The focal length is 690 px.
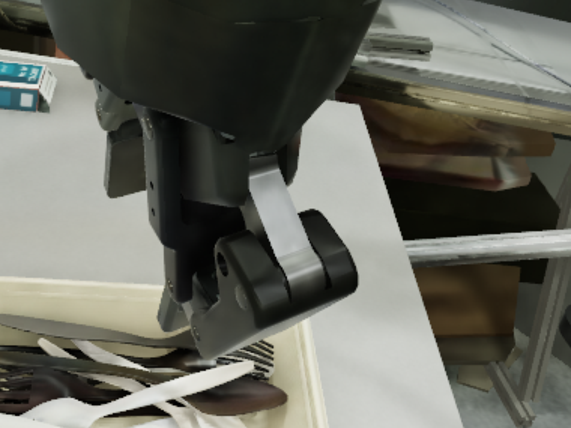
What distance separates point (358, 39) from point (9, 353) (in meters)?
0.366

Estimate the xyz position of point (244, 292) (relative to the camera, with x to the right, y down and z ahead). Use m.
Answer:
(-0.009, 0.017, 0.155)

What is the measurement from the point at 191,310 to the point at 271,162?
73 mm

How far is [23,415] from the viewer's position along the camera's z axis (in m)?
0.410

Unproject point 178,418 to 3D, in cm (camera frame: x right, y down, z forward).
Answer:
(-6.2, 12.0, 43.3)

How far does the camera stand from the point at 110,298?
1.531 feet

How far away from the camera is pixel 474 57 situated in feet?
3.919

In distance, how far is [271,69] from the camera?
0.432ft

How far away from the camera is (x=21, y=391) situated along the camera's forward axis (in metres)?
0.421

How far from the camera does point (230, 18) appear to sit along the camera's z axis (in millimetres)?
117

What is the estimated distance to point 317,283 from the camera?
16.0cm

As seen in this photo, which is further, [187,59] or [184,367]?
[184,367]

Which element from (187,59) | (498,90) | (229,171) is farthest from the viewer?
(498,90)

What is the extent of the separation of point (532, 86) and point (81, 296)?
91.0 centimetres

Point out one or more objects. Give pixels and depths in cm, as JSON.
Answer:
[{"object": "black plastic fork", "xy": [47, 379], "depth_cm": 42.7}, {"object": "white plastic fork", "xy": [62, 416], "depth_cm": 41.1}]

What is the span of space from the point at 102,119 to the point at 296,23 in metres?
0.127

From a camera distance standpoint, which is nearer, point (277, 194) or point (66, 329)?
point (277, 194)

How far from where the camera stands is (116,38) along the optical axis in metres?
0.129
